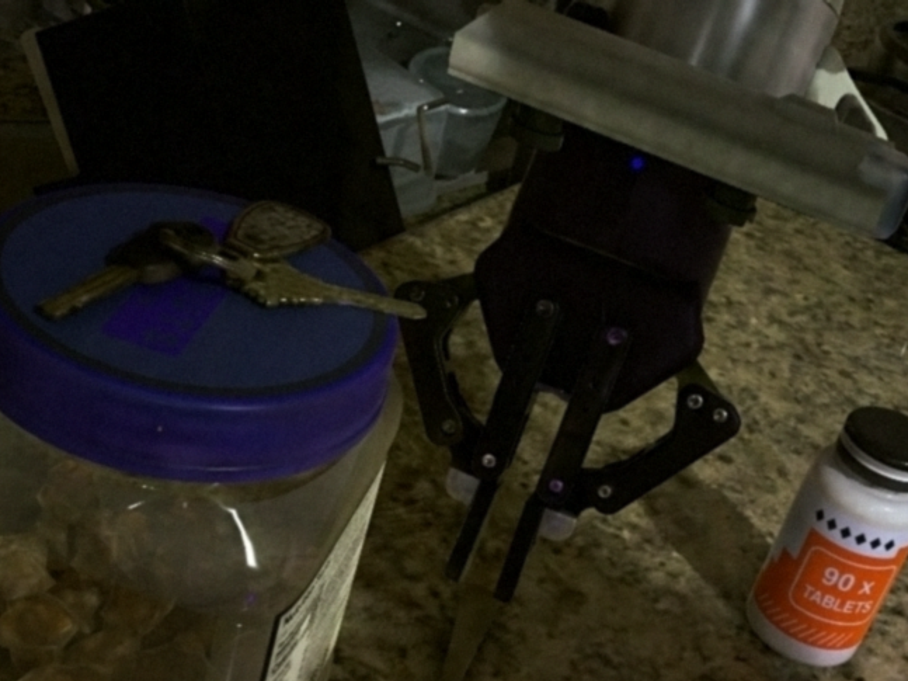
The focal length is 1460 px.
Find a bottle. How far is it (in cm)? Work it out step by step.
Location: (817, 596)
Edges: (777, 534), (889, 587)
Apparent size = √((889 − 777)² + (587 − 534)²) = 124 px
Real size ≈ 5.0 cm
Depth = focal length × real size ÷ apparent size = 1460 × 5.0 ÷ 124 = 58.9 cm
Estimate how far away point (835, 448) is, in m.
0.590
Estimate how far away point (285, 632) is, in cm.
39.1
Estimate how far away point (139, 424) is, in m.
0.352
